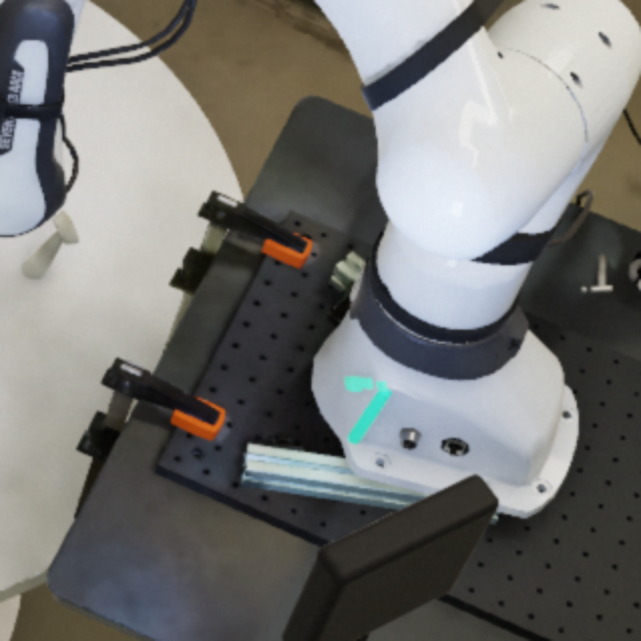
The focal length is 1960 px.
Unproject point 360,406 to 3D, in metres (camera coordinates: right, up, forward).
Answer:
(0.031, -0.067, 1.531)

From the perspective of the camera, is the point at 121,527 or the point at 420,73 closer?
the point at 420,73

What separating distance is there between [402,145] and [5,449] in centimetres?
72.8

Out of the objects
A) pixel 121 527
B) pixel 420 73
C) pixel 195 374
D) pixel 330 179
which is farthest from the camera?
pixel 330 179

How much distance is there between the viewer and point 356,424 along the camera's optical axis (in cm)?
154.2

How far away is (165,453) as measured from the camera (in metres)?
1.563

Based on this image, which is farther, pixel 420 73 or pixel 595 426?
pixel 595 426

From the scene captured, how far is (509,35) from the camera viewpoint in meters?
1.333

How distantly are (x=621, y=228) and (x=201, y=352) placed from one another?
0.444 meters

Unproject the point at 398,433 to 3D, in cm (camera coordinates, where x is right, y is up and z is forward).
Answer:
(6.1, -8.8, 154.2)

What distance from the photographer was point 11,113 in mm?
1530

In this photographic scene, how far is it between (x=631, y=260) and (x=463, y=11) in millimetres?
595

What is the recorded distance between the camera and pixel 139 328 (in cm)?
198.2

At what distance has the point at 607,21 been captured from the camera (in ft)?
4.448

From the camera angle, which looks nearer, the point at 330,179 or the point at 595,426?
the point at 595,426

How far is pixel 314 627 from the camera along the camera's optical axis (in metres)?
1.069

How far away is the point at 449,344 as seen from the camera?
1470 millimetres

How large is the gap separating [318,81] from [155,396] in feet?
5.824

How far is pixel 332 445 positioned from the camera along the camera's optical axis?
160.5 cm

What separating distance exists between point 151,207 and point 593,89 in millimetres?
837

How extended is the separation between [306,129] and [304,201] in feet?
0.293

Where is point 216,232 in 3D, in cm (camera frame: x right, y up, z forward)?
(-9.2, 7.8, 172.3)

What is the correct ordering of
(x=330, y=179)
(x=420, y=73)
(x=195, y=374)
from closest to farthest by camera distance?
(x=420, y=73) → (x=195, y=374) → (x=330, y=179)
